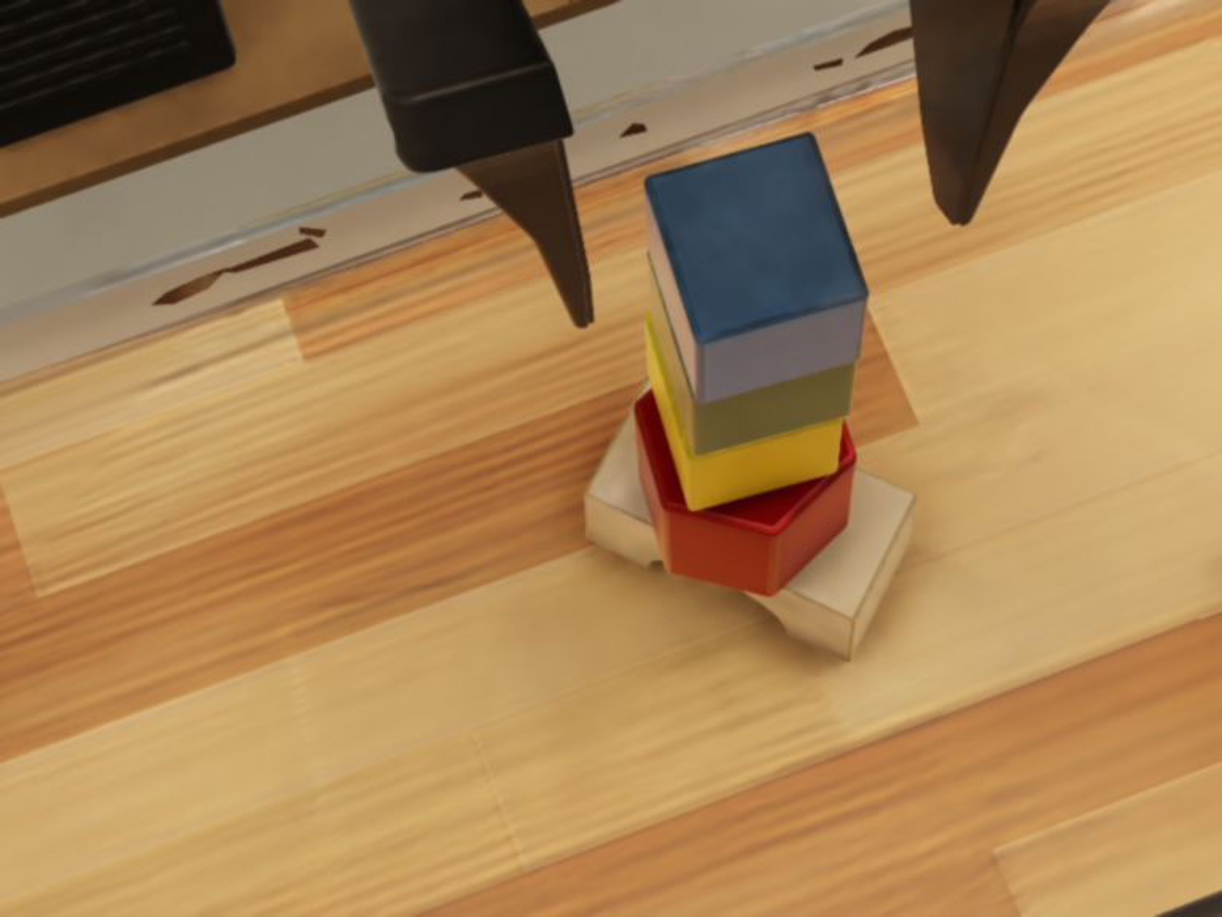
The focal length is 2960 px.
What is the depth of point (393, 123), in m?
0.350
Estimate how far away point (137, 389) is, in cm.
63.3
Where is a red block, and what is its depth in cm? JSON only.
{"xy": [737, 532], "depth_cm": 54.7}
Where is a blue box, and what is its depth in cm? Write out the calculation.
Pixel: (708, 231)
Endpoints: (725, 154), (789, 380)
Size in pixels = √((789 − 725)² + (380 − 154)²) = 235 px
Real size ≈ 3.9 cm
Depth = focal length × real size / size in pixels = 2960 × 3.9 / 235 = 49.1 cm
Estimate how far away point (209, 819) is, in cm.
60.0
